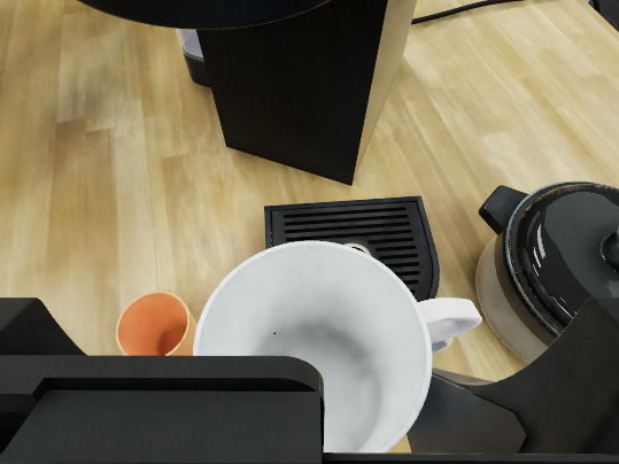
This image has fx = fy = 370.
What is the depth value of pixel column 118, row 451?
33 millimeters

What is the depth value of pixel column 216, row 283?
280 millimeters

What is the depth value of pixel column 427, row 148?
349 millimeters

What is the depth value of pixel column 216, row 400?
38 millimeters

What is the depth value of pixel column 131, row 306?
217 millimeters

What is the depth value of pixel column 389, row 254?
261 millimeters

